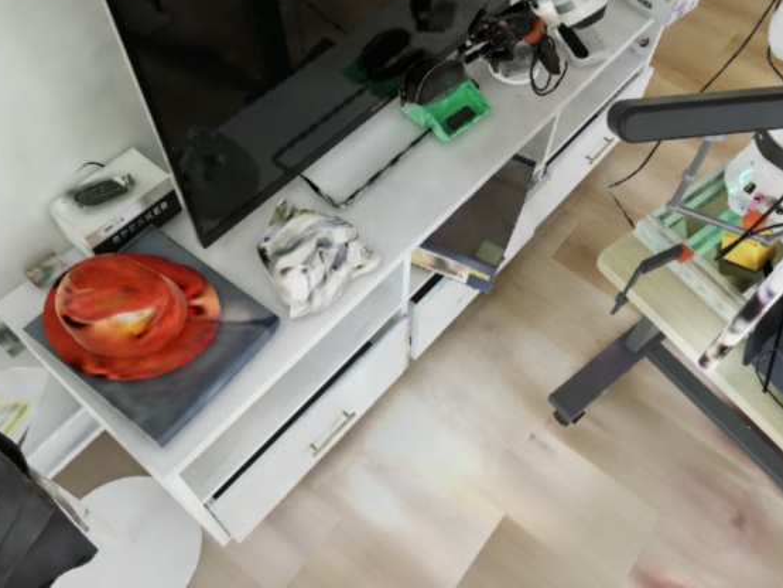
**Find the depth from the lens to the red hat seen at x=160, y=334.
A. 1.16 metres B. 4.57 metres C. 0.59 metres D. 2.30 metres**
A

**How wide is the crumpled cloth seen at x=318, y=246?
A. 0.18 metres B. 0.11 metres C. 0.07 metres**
A

